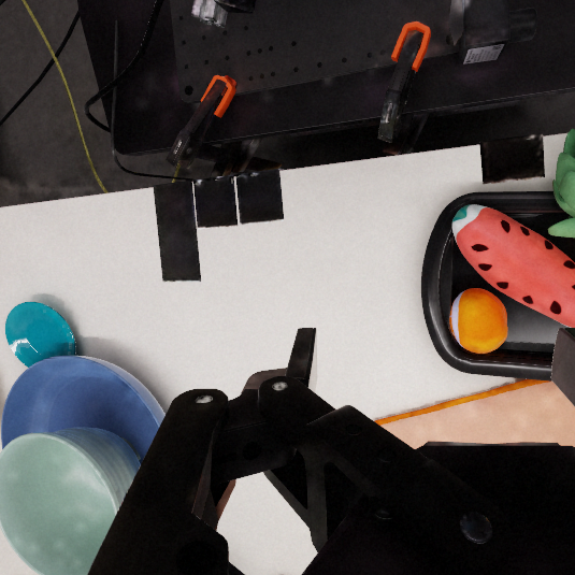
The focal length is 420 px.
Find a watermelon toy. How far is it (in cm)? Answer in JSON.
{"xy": [538, 279], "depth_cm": 32.0}
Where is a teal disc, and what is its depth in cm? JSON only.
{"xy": [31, 339], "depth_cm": 52.4}
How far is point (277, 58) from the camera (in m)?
0.436
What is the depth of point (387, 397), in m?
0.413
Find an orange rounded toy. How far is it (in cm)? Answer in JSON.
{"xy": [475, 330], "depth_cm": 33.2}
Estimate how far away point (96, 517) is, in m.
0.497
